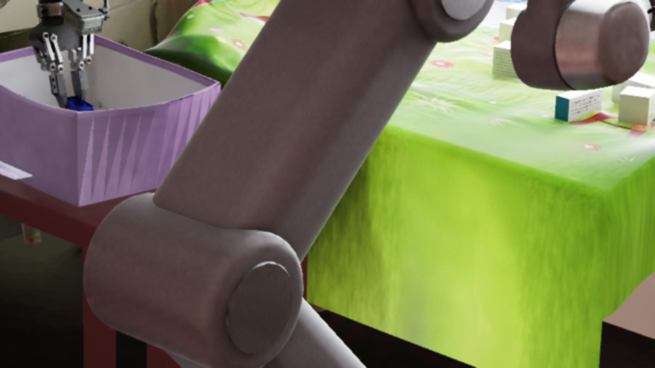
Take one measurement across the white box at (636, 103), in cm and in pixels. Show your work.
Physical size ≈ 5.1 cm
Edges: (634, 124), (639, 87)
Size in pixels = sqrt((639 - 634)^2 + (124 - 87)^2) = 37 px
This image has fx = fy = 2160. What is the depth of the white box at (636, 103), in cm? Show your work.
Distance from the camera = focal length * physical size / size in pixels = 2160 * 5.1 / 37 = 297.7 cm
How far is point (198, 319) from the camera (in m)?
2.19
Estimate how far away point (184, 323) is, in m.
2.20
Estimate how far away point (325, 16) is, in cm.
233.6
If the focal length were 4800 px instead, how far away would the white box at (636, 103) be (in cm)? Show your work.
Distance from the camera = focal length * physical size / size in pixels = 4800 * 5.1 / 37 = 661.6 cm
